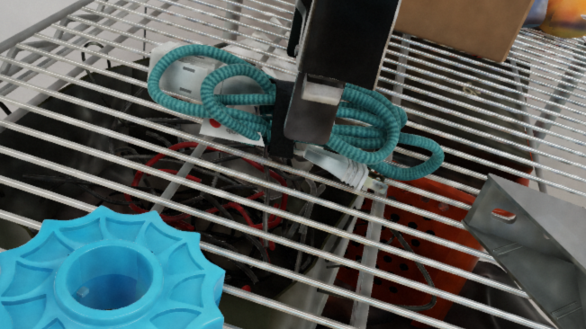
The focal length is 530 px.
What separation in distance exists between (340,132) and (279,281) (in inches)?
9.93

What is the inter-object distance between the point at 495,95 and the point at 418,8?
0.12 meters

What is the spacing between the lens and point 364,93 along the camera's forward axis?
309 millimetres

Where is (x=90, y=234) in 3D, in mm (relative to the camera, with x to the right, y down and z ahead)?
(-79, 27, 207)

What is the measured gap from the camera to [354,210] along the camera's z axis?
30.2 cm

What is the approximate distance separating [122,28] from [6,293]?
2.759 feet

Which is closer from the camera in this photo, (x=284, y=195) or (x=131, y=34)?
(x=131, y=34)

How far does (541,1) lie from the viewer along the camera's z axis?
1.954 ft

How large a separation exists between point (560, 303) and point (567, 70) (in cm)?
37.0

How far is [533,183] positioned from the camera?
0.93 m

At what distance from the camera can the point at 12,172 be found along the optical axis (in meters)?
0.45

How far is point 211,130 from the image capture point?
0.965ft

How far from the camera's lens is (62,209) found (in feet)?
1.70

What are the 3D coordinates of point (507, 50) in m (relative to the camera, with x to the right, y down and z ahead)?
(0.212, -0.113, 0.515)

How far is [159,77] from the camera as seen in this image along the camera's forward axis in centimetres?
29.3

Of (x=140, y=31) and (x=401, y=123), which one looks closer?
(x=401, y=123)

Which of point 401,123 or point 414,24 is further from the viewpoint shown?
point 414,24
